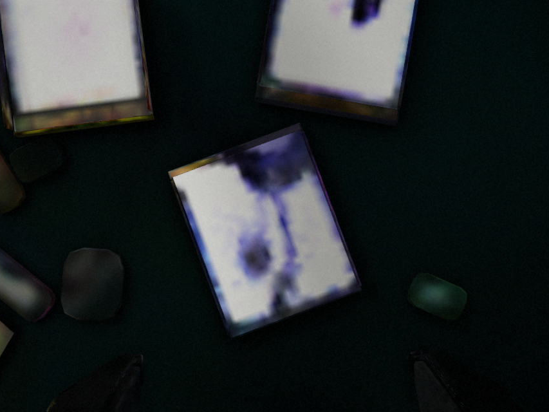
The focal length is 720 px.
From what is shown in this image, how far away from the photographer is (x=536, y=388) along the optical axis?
142 millimetres

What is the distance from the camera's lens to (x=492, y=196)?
0.467 ft

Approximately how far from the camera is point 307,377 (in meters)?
0.14

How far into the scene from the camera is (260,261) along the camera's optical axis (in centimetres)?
13.5

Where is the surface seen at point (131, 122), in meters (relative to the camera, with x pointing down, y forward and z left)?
(-0.016, 0.139, 0.027)

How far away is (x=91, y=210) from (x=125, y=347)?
0.03 m

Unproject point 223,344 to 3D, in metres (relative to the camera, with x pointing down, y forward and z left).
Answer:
(0.027, 0.140, 0.010)

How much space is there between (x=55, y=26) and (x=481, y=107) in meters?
0.08

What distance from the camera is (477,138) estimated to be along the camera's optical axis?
0.14 m

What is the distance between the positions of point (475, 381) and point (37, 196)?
88 millimetres

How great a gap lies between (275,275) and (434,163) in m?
0.04

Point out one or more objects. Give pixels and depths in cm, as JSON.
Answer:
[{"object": "flat rectangular block", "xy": [259, 190], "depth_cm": 13.6}]

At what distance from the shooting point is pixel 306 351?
5.53 inches

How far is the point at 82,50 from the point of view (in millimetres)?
135

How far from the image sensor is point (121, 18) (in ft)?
0.44
